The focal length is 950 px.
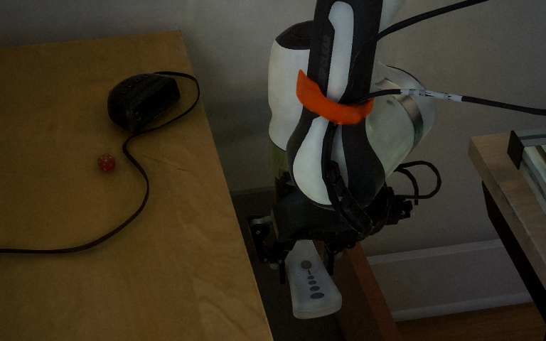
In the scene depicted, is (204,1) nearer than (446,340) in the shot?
Yes

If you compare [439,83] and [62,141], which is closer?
[62,141]

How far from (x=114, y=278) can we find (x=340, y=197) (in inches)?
10.54

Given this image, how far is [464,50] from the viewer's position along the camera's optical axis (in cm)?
163.5

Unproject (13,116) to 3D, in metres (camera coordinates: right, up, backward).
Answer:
(-0.340, 0.070, -1.237)

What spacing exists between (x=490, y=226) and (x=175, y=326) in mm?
1107

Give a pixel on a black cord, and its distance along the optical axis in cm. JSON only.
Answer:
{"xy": [52, 251], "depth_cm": 103.0}

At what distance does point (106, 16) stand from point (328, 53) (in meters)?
0.691

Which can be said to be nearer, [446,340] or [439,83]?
[439,83]

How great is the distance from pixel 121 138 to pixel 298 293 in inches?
11.69

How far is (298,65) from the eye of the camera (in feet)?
3.168

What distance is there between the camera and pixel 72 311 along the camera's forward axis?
3.173 feet

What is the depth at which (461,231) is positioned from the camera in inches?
75.17

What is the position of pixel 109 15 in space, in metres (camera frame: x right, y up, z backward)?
(-0.251, 0.239, -1.455)

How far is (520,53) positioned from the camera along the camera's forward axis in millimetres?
1664

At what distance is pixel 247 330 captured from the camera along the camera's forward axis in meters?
0.950

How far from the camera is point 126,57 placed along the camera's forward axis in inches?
53.44

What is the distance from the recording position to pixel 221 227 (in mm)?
1072
